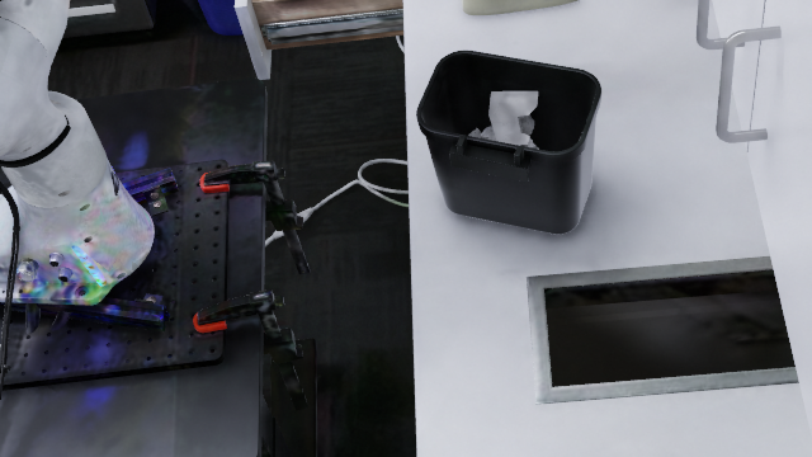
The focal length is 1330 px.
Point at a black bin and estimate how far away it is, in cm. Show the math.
Pixel: (534, 202)
Opposite edges: (418, 126), (593, 156)
Apparent size = √((593 - 418)² + (156 - 126)²) = 178 px
Physical size ≈ 20.2 cm
Distance from the camera = focal length × physical size / apparent size = 1330 × 20.2 / 178 = 150.9 cm
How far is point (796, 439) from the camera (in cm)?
135.8
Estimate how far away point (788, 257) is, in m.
0.89
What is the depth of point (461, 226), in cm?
157.5
